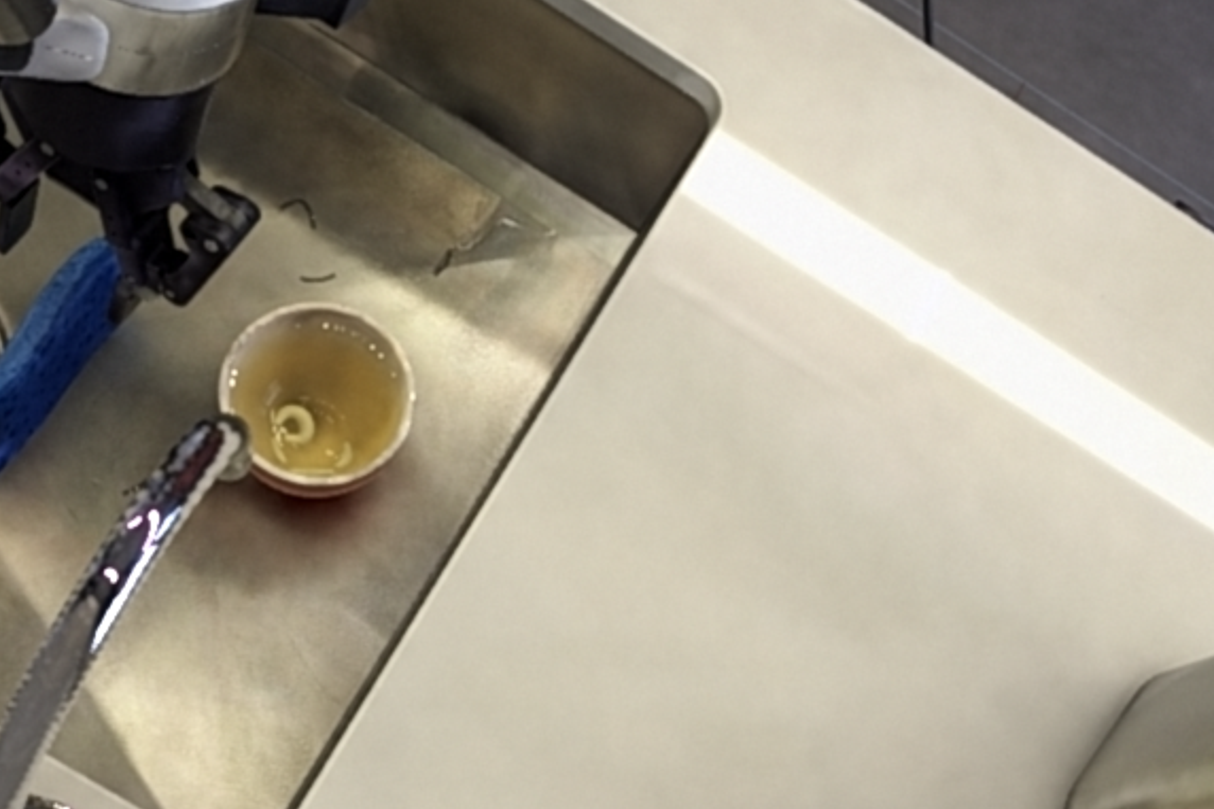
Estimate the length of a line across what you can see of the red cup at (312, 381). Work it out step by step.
Physical size ≈ 9.4 cm
Edges: (276, 310), (363, 483)
Size in the image = sqrt((363 - 276)^2 + (483 - 310)^2) = 194 px
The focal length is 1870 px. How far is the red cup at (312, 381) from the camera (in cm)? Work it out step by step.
Depth = focal length * physical size / size in the image = 1870 * 9.4 / 194 = 90.6 cm
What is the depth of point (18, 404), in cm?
87.0
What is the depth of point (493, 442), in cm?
97.0
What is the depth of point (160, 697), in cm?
89.2
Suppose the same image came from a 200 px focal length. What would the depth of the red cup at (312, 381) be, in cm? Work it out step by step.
Depth = focal length * physical size / size in the image = 200 * 9.4 / 194 = 9.7 cm
